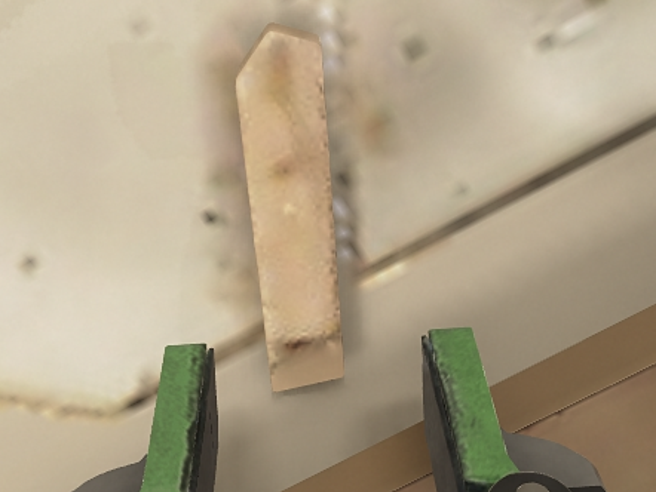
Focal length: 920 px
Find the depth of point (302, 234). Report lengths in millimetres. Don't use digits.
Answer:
two hundred millimetres
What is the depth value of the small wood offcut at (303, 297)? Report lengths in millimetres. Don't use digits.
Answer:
two hundred seven millimetres
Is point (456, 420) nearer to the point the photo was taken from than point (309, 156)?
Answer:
yes
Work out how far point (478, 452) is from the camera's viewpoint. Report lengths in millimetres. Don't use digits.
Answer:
one hundred twenty-nine millimetres
